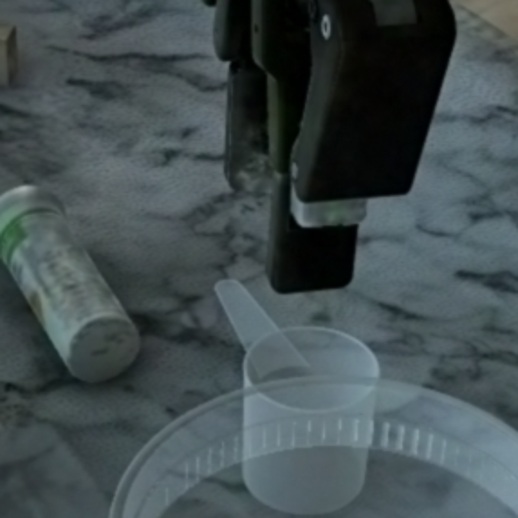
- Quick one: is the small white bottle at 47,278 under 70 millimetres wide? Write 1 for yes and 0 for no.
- 1
